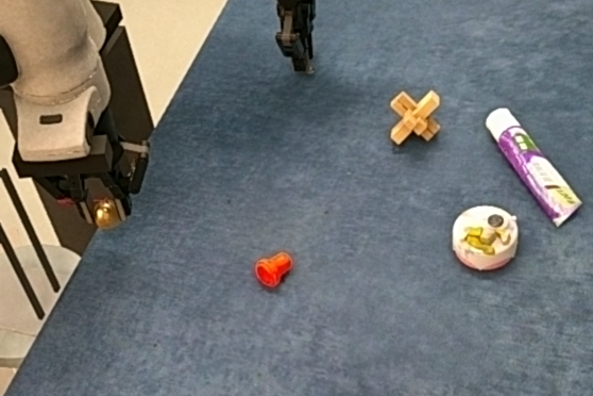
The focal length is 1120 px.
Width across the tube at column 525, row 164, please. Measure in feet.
0.1ft
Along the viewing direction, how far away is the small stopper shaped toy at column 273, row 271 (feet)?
4.0ft
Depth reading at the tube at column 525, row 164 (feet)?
4.2ft
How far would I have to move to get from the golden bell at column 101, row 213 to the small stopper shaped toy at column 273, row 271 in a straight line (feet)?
0.7ft
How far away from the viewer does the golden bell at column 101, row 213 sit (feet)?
4.0ft
